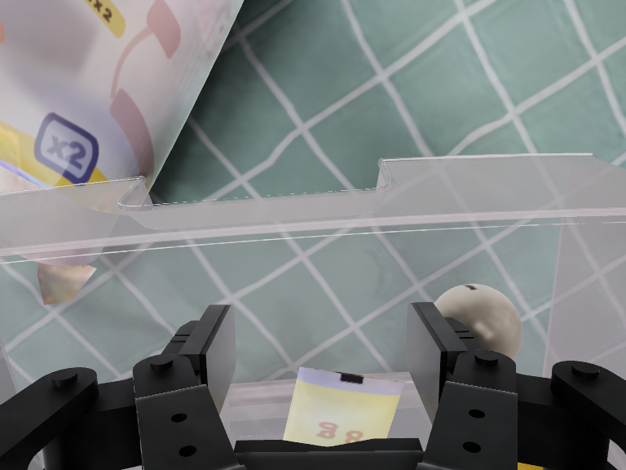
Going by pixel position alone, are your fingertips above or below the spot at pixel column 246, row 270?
Below.
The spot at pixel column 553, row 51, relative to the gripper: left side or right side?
Right.
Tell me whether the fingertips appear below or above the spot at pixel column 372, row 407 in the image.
Above.
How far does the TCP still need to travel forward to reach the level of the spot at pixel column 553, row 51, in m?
0.08m.
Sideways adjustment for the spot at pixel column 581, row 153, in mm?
Right: 81mm.
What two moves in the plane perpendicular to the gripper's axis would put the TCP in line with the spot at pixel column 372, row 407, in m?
Right: 0.02m; down: 0.03m.
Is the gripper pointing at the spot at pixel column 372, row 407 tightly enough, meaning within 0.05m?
Yes.
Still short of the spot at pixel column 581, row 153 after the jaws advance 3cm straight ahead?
No.
